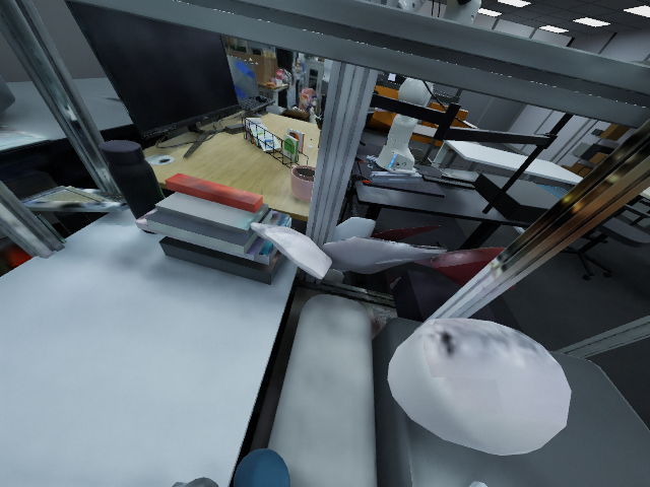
Prompt: What's nearer the camera in this picture, the book seen at (204, 187) or the point at (398, 480)?
Response: The point at (398, 480), it seems.

Prompt: What distance is there between the book seen at (204, 187) and the point at (418, 330)? Answer in cm.
Response: About 50.8 cm, straight-line.

Prompt: Tell me how far into the scene the point at (263, 157) sits, measured from the camera. Answer in cm.
Response: 94.7 cm.

Prompt: depth of the point at (194, 133) relative to the point at (418, 330), how much more
Answer in cm.
Response: That's about 79.6 cm.

Prompt: Where along the depth axis is the point at (364, 20), counting from the camera? Answer in cm.
Response: Around 15.4 cm.

Prompt: Camera distance of the point at (434, 255)? Answer in cm.
Response: Somewhere near 44.1 cm.

Prompt: For this image, is the point at (471, 254) less than 20 cm away from the camera?
Response: no

Prompt: Judging from the image, how far is the point at (194, 133) from the point at (471, 254)? Answer in cm.
Response: They're about 125.9 cm apart.

